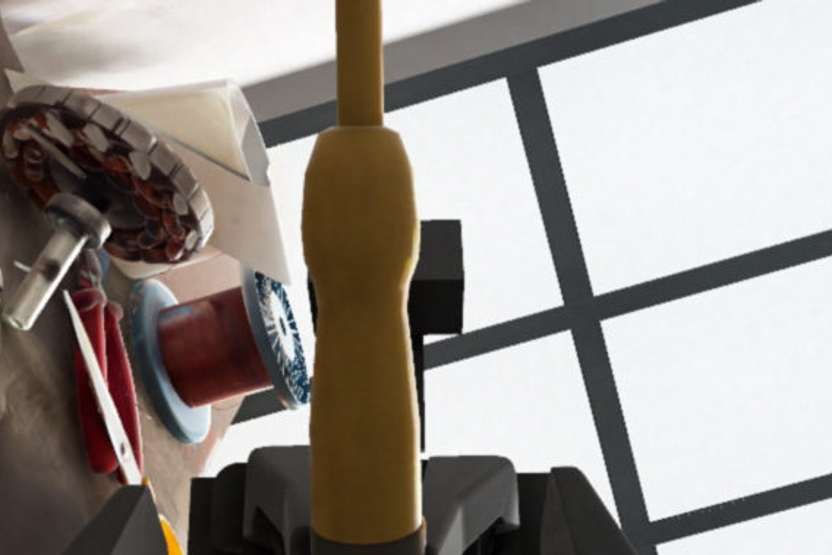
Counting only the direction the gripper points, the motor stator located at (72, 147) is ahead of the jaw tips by 34.8 centimetres.
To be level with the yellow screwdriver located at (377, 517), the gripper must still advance 1.6 centimetres.
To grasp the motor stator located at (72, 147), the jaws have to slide left.
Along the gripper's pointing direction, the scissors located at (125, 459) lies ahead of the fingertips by 27.5 centimetres.
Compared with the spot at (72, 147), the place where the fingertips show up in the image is lower.
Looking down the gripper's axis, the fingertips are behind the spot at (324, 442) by 2.3 centimetres.
